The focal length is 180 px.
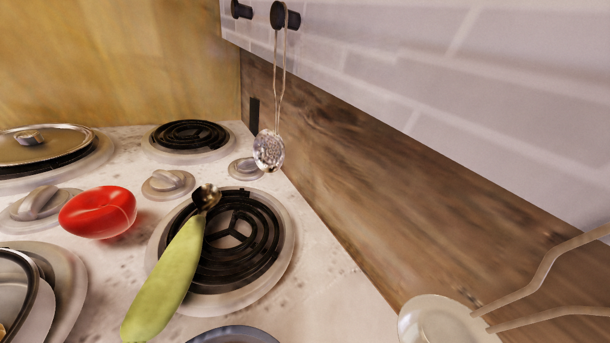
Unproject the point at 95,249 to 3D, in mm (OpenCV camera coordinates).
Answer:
(-179, 67, 152)

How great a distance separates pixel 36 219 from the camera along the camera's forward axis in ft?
0.511

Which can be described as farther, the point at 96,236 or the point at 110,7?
the point at 110,7

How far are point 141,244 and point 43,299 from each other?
6.4 centimetres

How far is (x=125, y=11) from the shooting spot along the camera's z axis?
23.3cm

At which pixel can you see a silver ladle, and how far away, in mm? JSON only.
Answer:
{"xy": [455, 328], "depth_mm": 89}

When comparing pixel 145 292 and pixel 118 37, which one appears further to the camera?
pixel 118 37

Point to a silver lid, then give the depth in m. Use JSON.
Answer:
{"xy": [30, 141], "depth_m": 0.197}

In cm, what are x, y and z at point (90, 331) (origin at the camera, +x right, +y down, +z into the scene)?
(-14.0, 10.4, 11.5)

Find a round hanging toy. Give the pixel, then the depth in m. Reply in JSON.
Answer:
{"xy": [256, 150], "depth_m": 0.213}

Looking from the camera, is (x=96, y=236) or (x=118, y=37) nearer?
(x=96, y=236)

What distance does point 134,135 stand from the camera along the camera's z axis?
0.285m

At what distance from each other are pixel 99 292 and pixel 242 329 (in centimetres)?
14.3

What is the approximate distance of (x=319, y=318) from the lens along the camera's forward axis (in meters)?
0.144

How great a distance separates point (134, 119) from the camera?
0.303 metres

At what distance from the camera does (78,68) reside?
24.0 centimetres

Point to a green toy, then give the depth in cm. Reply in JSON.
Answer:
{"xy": [165, 293], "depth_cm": 11.2}

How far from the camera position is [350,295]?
16.2 cm

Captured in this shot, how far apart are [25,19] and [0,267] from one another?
0.918 ft

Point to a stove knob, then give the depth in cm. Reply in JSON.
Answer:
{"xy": [39, 204], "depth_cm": 15.8}

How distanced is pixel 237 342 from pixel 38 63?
1.297 feet

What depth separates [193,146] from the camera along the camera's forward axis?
0.265 meters
